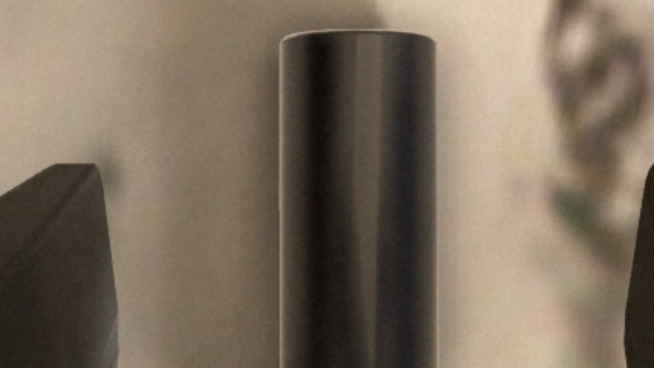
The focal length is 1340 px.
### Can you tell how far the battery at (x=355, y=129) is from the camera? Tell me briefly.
Somewhere near 11.2cm.

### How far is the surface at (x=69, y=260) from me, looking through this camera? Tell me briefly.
Roughly 7.2cm from the viewpoint.

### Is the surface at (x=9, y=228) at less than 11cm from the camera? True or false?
true

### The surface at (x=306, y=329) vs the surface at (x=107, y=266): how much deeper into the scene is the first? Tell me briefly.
3.0cm farther.

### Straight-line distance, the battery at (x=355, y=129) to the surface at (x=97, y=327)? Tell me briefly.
3.8cm

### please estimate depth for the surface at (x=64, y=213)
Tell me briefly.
Depth: 7.1cm.

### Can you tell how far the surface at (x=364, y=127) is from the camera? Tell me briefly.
Estimated at 11.2cm.

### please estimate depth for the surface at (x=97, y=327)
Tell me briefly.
Somewhere near 8.0cm.

